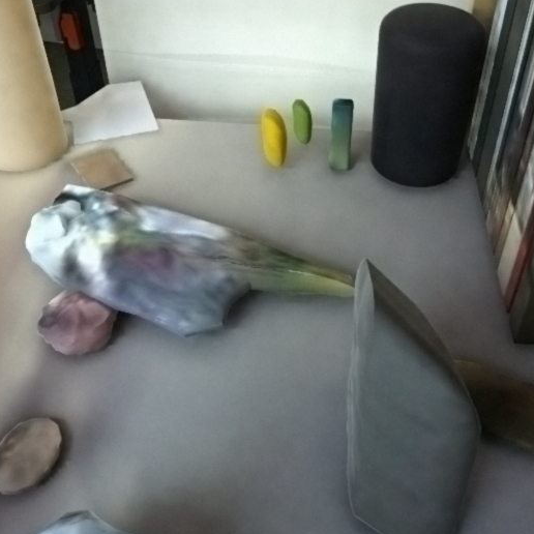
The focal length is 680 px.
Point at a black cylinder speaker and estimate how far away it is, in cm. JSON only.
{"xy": [410, 95], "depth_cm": 66.1}
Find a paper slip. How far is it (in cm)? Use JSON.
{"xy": [122, 107], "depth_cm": 84.2}
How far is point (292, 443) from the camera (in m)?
0.501
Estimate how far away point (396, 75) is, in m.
0.657
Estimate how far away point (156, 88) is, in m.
0.913
